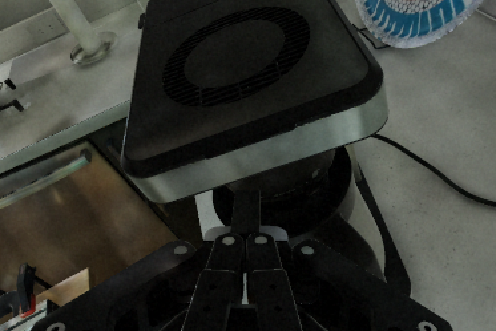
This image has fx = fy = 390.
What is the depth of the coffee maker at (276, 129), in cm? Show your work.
Real size ≈ 16.3 cm
Edge pixels: (122, 149), (388, 115)
Apparent size = √((388 - 122)² + (149 - 115)²) = 268 px
Depth = focal length · real size / apparent size = 390 · 16.3 / 268 = 23.7 cm
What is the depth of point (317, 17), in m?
0.275
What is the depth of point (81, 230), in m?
1.221
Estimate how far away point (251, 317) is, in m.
0.122
